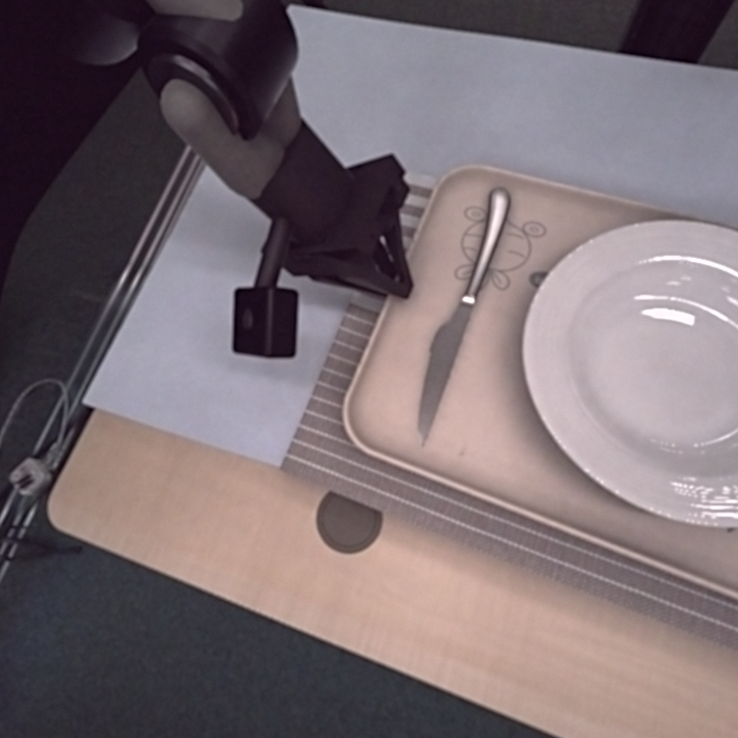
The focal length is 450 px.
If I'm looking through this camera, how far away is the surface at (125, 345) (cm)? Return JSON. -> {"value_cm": 40.3}
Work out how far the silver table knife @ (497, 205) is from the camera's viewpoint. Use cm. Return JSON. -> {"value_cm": 37.8}
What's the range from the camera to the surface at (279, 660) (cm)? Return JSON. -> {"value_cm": 88.3}
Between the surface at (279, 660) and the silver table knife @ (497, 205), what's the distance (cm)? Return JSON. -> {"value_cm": 91.3}
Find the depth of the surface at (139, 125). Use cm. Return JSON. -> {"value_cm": 141.0}
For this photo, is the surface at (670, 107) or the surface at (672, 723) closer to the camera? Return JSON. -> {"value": "surface at (672, 723)"}
